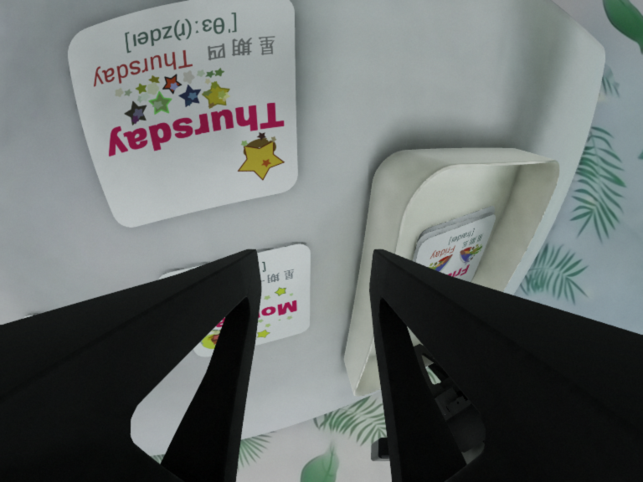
Say whether point [64, 203] is less than 7.8 cm from the pincer tips. No
Compute the lateral displacement of point [333, 346] from the center of the fingertips. (Unit: cm) Right: 1.4 cm
Is the robot's tool lined up with point [204, 5], allowing 4 cm of error? No
